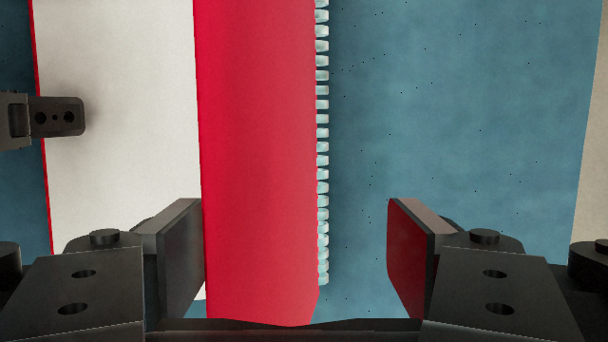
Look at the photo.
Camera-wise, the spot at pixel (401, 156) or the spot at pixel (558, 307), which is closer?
spot at pixel (558, 307)
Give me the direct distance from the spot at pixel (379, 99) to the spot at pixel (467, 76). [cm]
5.6
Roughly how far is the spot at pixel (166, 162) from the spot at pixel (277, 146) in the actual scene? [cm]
11.7
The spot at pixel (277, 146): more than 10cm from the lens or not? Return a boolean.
true
